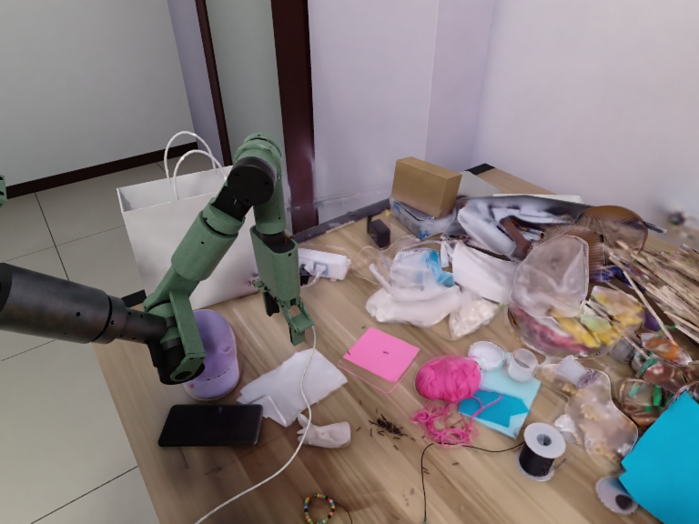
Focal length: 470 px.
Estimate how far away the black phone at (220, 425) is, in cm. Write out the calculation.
True size ≈ 16.5 cm
Endpoints: (163, 425), (260, 425)
Size in pixels = 260 - 163 = 97 px
Depth = focal length · true size / size in pixels = 470 · 16.5 / 97 = 79.9 cm
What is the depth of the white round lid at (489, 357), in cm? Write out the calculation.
True size ≈ 7.1 cm
Endpoints: (473, 343), (499, 366)
Size in pixels = √((499 - 473)² + (366 - 343)²) = 35 px
Depth = focal length · true size / size in pixels = 470 · 7.1 / 35 = 95.3 cm
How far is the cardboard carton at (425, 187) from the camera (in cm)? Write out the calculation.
True size ≈ 17.8 cm
Endpoints: (394, 176), (455, 198)
Size in pixels = √((455 - 394)² + (198 - 176)²) = 65 px
Depth = focal length · true size / size in pixels = 470 · 17.8 / 65 = 128.7 cm
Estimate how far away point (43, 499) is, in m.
1.460
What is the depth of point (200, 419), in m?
0.815
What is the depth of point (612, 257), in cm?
100.6
